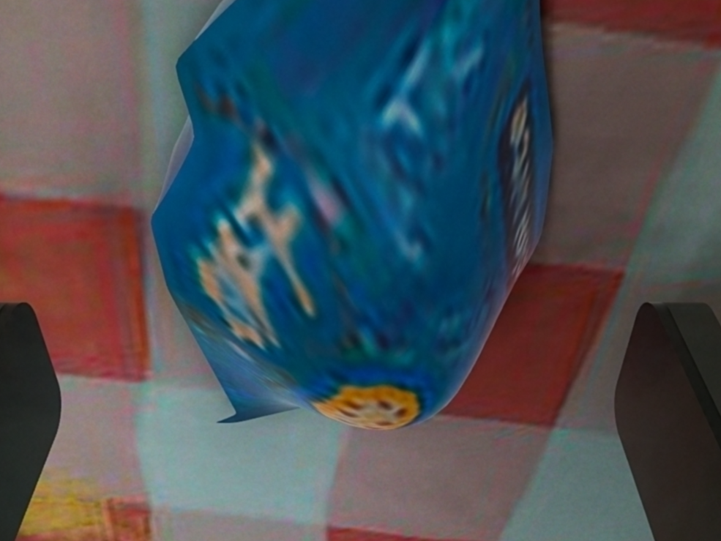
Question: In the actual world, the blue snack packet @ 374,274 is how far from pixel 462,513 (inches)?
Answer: around 3.9 inches

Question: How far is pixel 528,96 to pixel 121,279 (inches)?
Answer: around 3.0 inches

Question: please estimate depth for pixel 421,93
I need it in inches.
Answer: around 3.8 inches

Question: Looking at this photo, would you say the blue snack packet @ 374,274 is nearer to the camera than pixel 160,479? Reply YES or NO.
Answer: YES

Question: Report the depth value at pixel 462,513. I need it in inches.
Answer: around 7.2 inches

